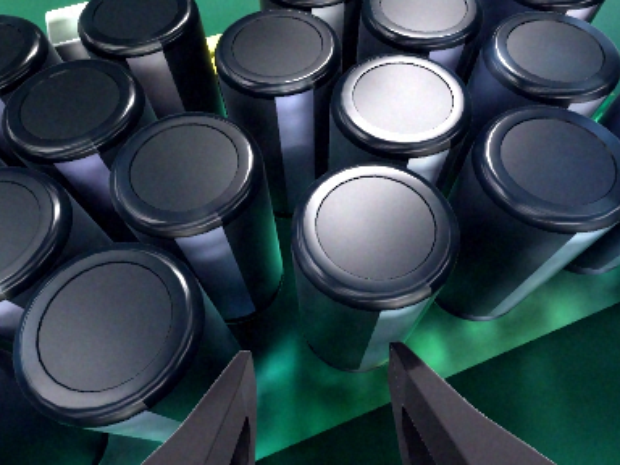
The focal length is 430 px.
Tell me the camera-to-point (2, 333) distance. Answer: approx. 9.4 centimetres
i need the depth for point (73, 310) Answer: approx. 8.0 centimetres
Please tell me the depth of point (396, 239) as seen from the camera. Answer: approx. 8.6 centimetres
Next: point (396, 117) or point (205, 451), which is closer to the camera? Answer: point (205, 451)
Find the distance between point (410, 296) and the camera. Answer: approx. 8.0 centimetres
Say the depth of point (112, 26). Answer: approx. 12.1 centimetres
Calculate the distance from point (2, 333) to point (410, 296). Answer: approx. 8.9 centimetres
